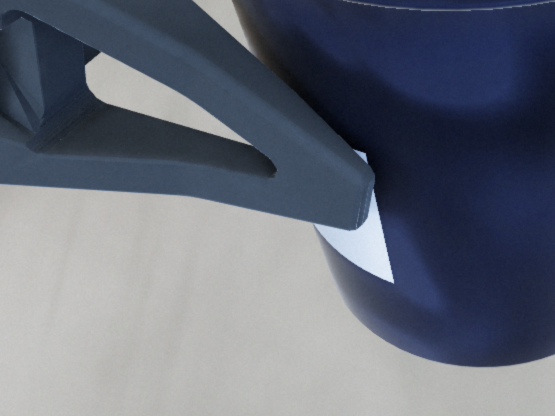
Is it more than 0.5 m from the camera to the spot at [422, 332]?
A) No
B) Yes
A
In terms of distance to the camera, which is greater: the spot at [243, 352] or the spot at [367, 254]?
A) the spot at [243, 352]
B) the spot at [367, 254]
A
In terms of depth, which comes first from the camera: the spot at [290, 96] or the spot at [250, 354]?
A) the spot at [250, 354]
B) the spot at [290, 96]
B
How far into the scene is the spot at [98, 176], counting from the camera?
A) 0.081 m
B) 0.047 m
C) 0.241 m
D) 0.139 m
C
